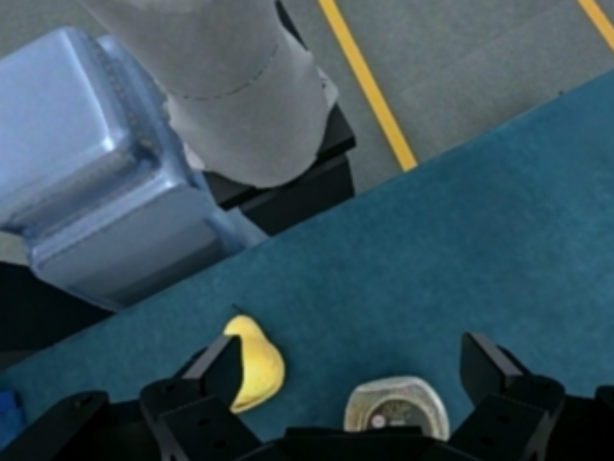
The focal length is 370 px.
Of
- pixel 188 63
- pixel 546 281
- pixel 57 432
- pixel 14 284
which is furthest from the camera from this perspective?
pixel 14 284

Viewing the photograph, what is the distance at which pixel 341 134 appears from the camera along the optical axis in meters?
0.421

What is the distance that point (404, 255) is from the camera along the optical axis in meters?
0.396

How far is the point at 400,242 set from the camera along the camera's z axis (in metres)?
0.401

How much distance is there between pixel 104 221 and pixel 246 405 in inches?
13.10

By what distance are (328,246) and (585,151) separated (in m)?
0.302

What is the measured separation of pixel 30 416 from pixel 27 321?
0.185m

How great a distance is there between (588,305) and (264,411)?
0.353m

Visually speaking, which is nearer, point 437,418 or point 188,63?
point 188,63

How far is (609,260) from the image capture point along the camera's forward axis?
35.1cm

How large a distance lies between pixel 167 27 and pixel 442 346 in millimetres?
347

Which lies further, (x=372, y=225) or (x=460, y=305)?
(x=372, y=225)

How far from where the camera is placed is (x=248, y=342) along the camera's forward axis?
36.1 centimetres

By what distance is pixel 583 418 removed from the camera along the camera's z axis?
82mm

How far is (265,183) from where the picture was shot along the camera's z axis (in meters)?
0.421

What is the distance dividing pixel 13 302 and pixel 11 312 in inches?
0.72

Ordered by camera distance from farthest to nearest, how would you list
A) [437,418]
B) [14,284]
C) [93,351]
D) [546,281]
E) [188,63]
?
[14,284], [93,351], [546,281], [437,418], [188,63]

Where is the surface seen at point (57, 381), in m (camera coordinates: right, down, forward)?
(-0.270, 0.171, 0.439)

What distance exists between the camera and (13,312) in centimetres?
56.5

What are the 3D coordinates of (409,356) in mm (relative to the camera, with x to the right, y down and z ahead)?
(110, 133, 368)

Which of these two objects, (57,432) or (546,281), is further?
(546,281)

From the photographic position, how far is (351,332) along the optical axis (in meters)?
0.387

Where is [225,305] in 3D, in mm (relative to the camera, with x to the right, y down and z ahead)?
(-85, 86, 423)
